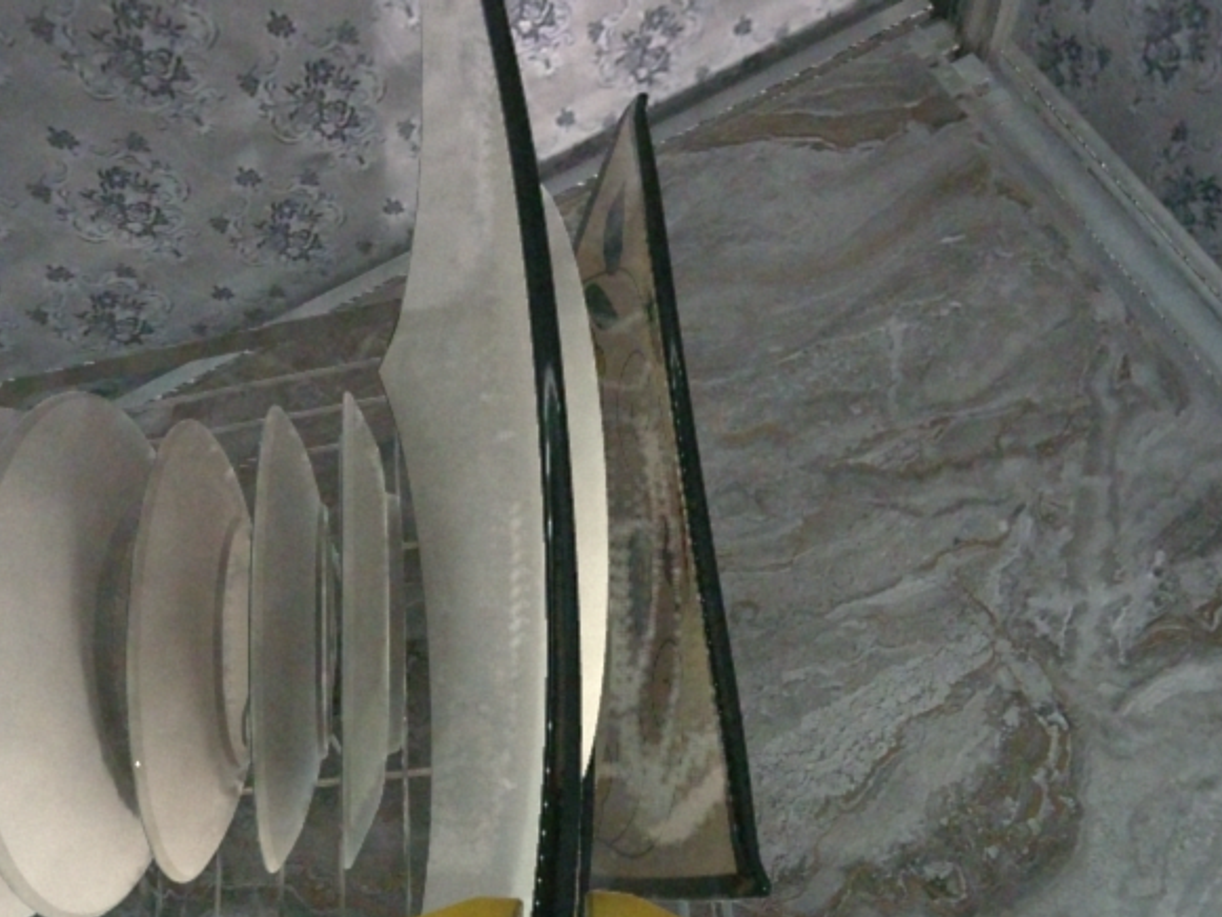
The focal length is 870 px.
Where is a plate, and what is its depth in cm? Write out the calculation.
Location: (297, 589)
Edge pixels: (289, 419), (289, 853)
Apparent span = 853 - 419 = 434 px
Actual span ≈ 15.7 cm
Distance from the camera = focal length · actual span / apparent span = 870 · 15.7 / 434 = 31.5 cm
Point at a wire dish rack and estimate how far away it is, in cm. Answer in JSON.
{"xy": [3, 392], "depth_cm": 40.6}
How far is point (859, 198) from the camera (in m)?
0.469
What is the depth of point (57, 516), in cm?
28.7
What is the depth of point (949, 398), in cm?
42.2
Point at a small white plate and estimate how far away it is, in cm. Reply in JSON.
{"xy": [184, 732], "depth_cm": 28.7}
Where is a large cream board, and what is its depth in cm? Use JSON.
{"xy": [465, 350], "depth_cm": 24.0}
